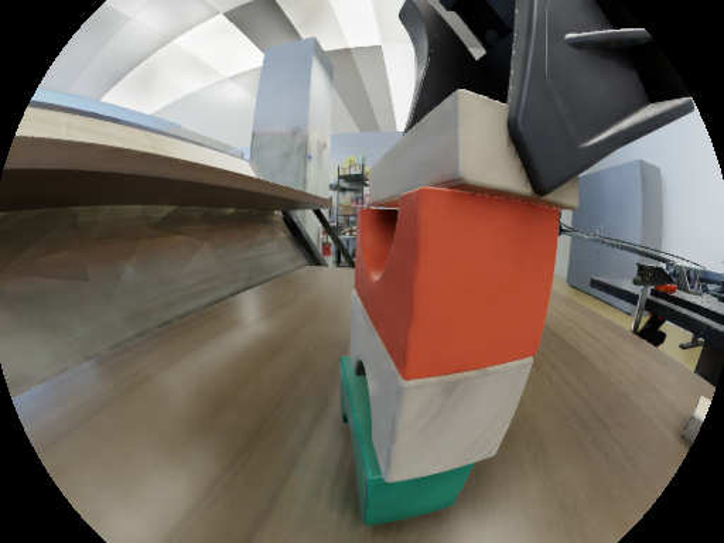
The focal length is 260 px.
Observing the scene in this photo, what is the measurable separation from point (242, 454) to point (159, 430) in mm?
42

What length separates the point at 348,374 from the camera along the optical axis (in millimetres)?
88

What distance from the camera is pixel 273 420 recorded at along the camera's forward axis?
9.6 cm

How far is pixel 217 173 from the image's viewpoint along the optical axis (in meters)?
0.168

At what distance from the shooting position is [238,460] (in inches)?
2.75

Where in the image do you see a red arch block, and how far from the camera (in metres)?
(468,297), 0.036 metres

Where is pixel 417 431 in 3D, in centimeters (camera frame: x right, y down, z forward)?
(1.0, 2.9, 3.9)

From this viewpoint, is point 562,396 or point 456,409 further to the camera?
point 562,396

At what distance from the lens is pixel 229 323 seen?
0.201 metres

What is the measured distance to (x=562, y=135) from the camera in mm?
28

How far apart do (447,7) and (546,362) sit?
226 millimetres

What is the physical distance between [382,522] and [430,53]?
0.175 m

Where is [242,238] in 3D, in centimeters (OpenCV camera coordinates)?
(-18.4, -5.1, 36.6)

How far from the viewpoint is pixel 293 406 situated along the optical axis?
0.107 meters

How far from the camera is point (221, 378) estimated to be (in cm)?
12.1

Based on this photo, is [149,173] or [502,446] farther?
[149,173]

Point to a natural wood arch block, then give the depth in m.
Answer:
(475, 410), 0.041 m

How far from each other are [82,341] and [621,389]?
0.357m

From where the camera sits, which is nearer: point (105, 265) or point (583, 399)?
point (583, 399)
